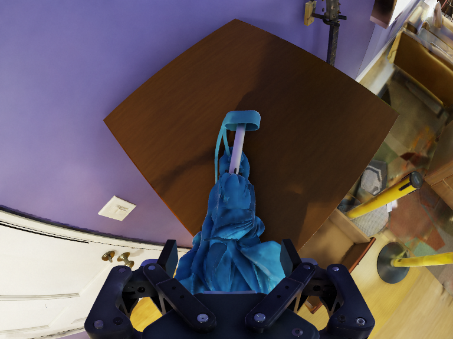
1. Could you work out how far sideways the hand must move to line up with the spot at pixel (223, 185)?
Left 0.2 in.
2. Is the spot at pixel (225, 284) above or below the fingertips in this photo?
Below.
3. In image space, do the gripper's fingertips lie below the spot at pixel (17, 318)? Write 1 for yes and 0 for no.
0.
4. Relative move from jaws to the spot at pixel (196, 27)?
Left 2.6 in, up 12.3 in, forward 11.9 in.
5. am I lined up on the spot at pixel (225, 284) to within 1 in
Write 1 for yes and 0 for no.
0
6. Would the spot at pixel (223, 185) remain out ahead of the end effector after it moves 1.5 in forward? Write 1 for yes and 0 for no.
1
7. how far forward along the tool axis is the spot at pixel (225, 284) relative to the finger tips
0.6 in.
